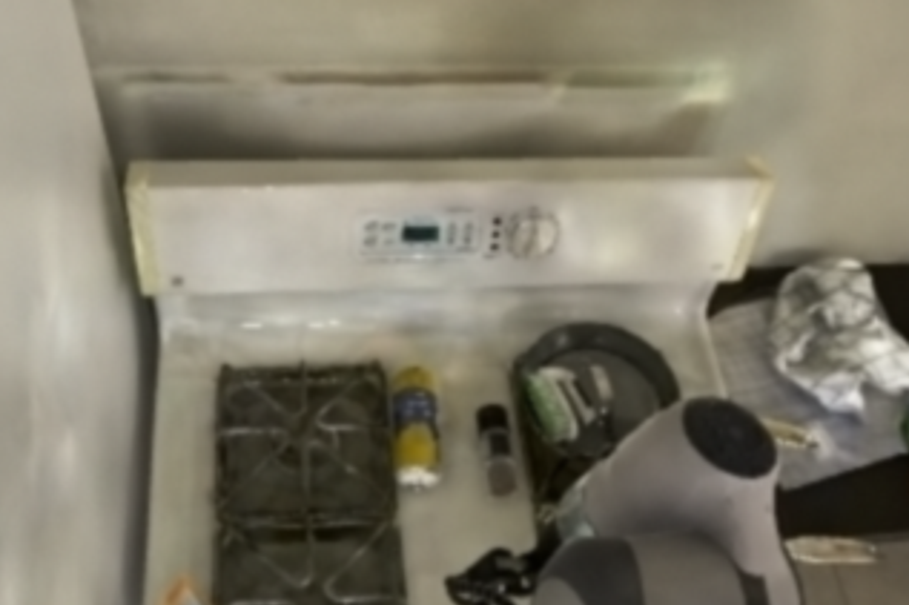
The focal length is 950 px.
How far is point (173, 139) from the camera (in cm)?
126.2
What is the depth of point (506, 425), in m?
1.20
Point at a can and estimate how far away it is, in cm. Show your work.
Position in the image: (425, 417)
Opposite edges: (412, 367), (419, 486)
Span in pixels = √((419 − 412)² + (486 − 367)²) = 119 px
True span ≈ 15.2 cm
Distance from the camera = focal length × true span / span in pixels = 950 × 15.2 / 119 = 121.3 cm
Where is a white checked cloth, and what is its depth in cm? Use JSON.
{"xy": [824, 305], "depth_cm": 152.6}
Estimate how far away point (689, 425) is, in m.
0.62
